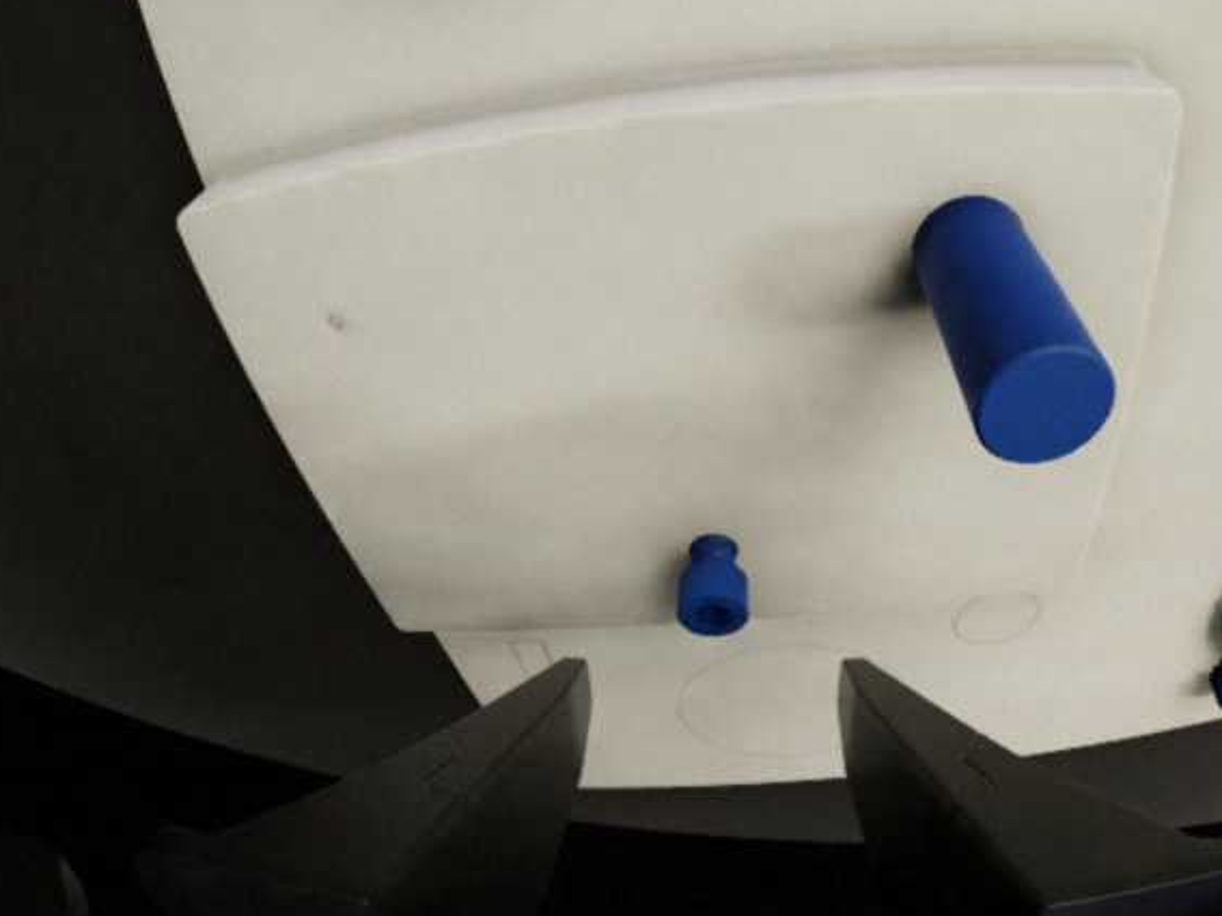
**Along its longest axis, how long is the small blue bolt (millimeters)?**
19

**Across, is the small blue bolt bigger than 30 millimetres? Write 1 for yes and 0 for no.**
0

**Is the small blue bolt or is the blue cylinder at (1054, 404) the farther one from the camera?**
small blue bolt

